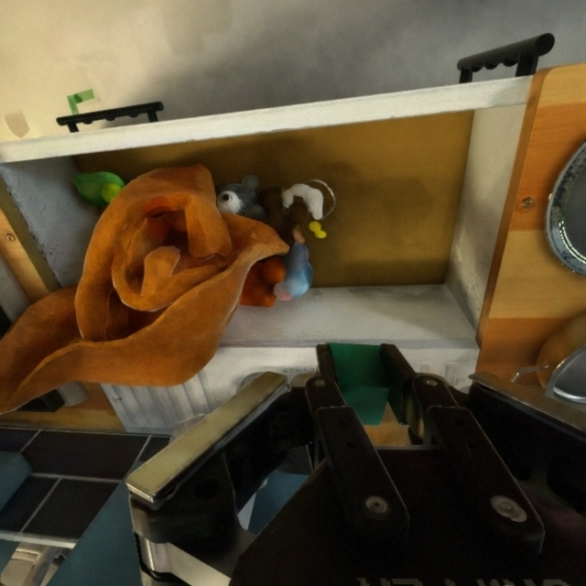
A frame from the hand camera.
**Question:** From where this photo was taken, how far away is the spot at pixel (16, 515)? (in inches)
**Answer:** roughly 11.0 inches

**Question:** Does the blue plush toy located at (298, 279) or the orange cloth located at (139, 246) sit farther from the camera?
**Answer:** the blue plush toy

**Question:** For the spot at pixel (161, 60) and the dark brown plush toy located at (278, 206), whose distance to the camera is larger?
**Answer:** the spot at pixel (161, 60)

